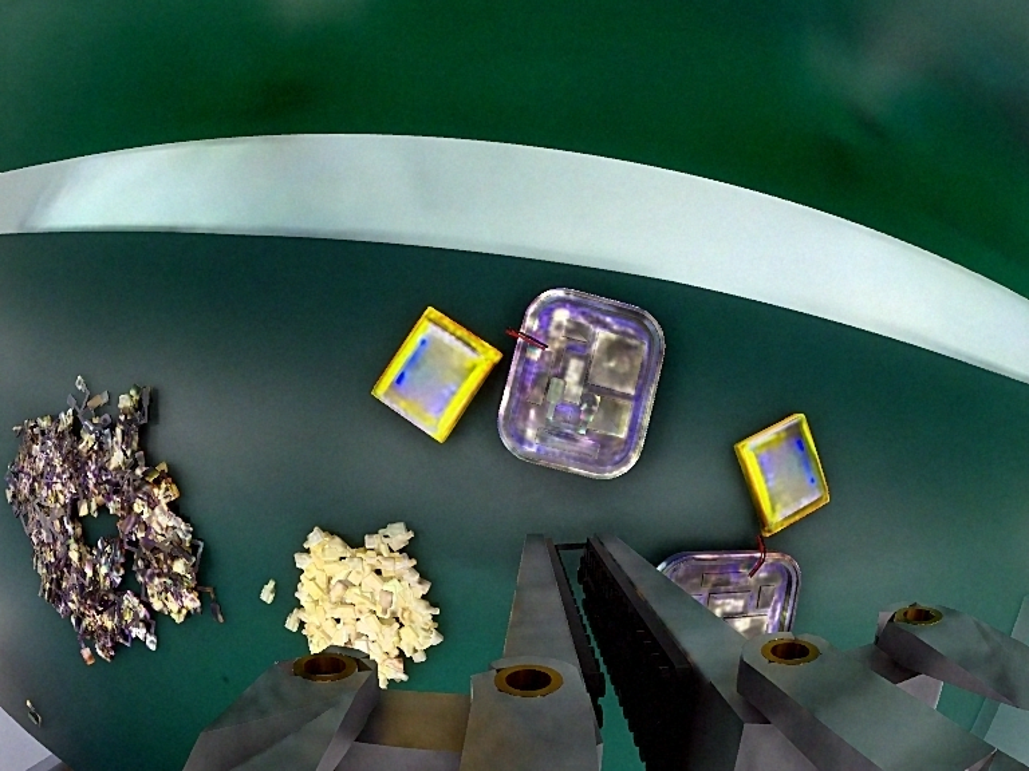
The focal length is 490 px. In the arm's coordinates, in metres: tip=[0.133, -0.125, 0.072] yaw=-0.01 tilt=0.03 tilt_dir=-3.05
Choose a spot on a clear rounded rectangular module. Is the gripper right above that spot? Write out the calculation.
Clear rounded rectangular module: pixel (602, 346)
Going straight down, the gripper lands at: (563, 553)
Gap right in the image ≈ 0.009 m
Gap up in the image ≈ 0.061 m
Image right, in the arm's axes = (cos(yaw), sin(yaw)) = (cos(-0.01), sin(-0.01)) = (1.000, -0.010)
Image up, in the arm's axes = (-sin(yaw), cos(yaw)) = (0.010, 1.000)
Move = gap right × image right + gap up × image up = 0.009 × (1.000, -0.010) + 0.061 × (0.010, 1.000) = (0.010, 0.061) m
New position = tip + move = (0.133, -0.125) + (0.010, 0.061) = (0.143, -0.064) m
Length of the move = √(0.010² + 0.061²) = 0.062 m
Lined up (within 0.02 m)? 0.062 ≥ 0.02, so no
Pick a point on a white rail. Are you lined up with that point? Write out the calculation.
White rail: pixel (767, 246)
Going straight down, the gripper lands at: (563, 553)
Gap right in the image ≈ 0.069 m
Gap up in the image ≈ 0.097 m
Image right, in the arm's axes = (cos(yaw), sin(yaw)) = (cos(-0.01), sin(-0.01)) = (1.000, -0.010)
Image up, in the arm's axes = (-sin(yaw), cos(yaw)) = (0.010, 1.000)
Move = gap right × image right + gap up × image up = 0.069 × (1.000, -0.010) + 0.097 × (0.010, 1.000) = (0.070, 0.096) m
New position = tip + move = (0.133, -0.125) + (0.070, 0.096) = (0.203, -0.029) m
Length of the move = √(0.070² + 0.096²) = 0.119 m
Lined up (within 0.02 m)? 0.119 ≥ 0.02, so no
